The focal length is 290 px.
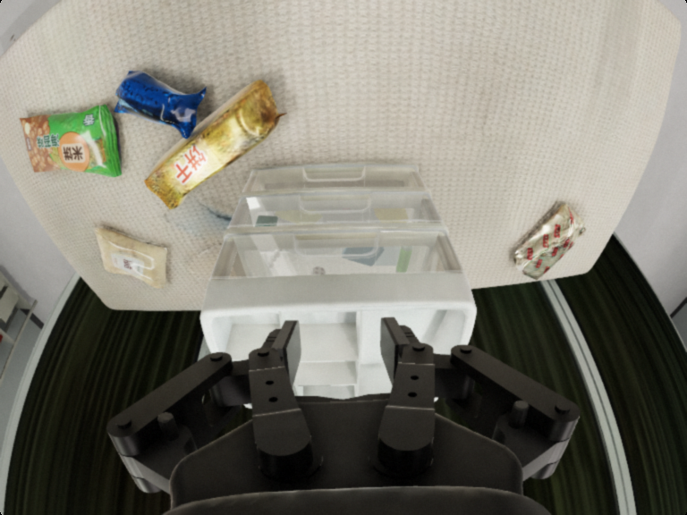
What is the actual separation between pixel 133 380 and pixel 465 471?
930 millimetres

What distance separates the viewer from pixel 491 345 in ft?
2.075

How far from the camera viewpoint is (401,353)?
11.7cm

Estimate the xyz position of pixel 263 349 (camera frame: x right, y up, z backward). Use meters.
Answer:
(-0.032, -0.036, -0.109)

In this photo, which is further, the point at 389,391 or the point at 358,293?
the point at 389,391

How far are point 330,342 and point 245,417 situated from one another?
1.957 ft

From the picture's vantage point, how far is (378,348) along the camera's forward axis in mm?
293

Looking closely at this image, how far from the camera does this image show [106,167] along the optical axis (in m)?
0.291

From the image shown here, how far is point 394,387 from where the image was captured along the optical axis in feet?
0.250

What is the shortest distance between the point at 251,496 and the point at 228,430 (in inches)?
31.20

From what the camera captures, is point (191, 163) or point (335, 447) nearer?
point (335, 447)

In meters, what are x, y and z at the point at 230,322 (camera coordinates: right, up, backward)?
(-0.101, -0.058, -0.246)

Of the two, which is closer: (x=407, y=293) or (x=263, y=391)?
(x=263, y=391)

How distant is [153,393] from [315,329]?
0.590 feet

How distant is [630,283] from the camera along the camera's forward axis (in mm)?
648

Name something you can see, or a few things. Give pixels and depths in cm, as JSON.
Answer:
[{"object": "beige snack bag", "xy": [132, 256], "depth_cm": 41.4}, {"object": "blue snack pack", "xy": [168, 105], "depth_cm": 24.1}, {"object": "silver snack pack", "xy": [566, 231], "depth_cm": 38.6}]

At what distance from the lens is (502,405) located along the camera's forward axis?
0.076 m

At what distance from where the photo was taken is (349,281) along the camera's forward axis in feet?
0.708
